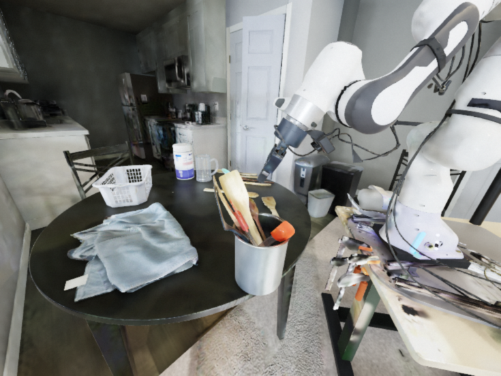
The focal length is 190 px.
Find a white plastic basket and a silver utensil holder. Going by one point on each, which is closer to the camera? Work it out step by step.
White plastic basket: at (121, 192), depth ≈ 96.3 cm
Silver utensil holder: at (260, 271), depth ≈ 43.2 cm
Compare the depths: 43.2 < 96.3
Answer: silver utensil holder
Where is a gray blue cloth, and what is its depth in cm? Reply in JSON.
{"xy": [121, 260], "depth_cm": 53.5}
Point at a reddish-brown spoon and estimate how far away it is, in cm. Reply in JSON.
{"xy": [252, 210], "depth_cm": 51.7}
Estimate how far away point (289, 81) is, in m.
2.075
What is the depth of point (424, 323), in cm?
44.9
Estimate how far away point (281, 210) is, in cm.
86.3
